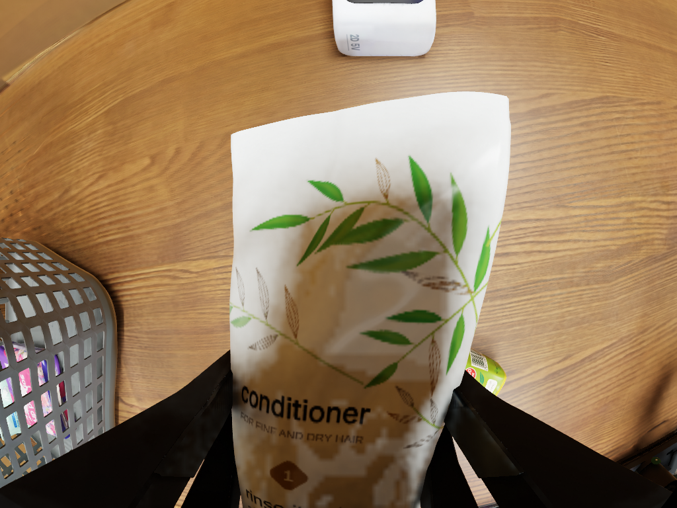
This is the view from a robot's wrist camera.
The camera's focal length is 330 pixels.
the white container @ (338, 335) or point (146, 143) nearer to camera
white container @ (338, 335)

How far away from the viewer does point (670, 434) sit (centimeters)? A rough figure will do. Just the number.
28

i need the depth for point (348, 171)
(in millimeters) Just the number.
69

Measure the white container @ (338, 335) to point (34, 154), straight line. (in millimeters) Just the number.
554

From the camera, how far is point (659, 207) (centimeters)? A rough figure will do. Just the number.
27

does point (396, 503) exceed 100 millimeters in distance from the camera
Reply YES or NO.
NO

